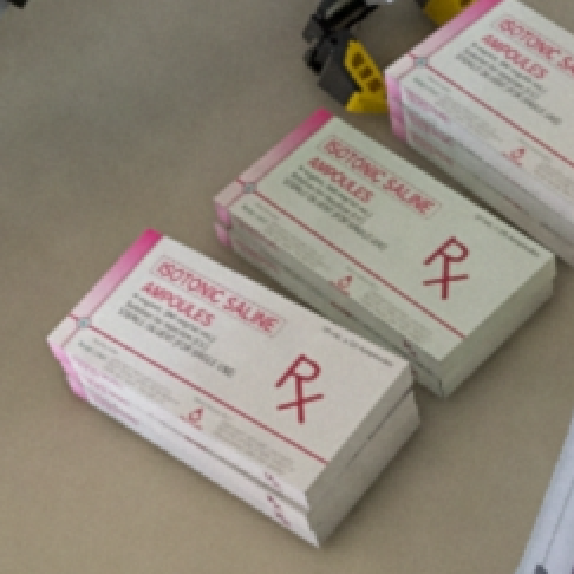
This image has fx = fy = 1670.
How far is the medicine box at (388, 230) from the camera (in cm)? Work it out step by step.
Actual span ≈ 11.7 cm
Edge pixels: (337, 302), (429, 174)
Span in the image = √((429 - 337)² + (302 - 174)²) = 158 px
Distance = focal length × actual span / span in the image = 1670 × 11.7 / 158 = 123.7 cm
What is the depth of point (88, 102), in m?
1.383
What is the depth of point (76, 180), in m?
1.332
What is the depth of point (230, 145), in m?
1.316
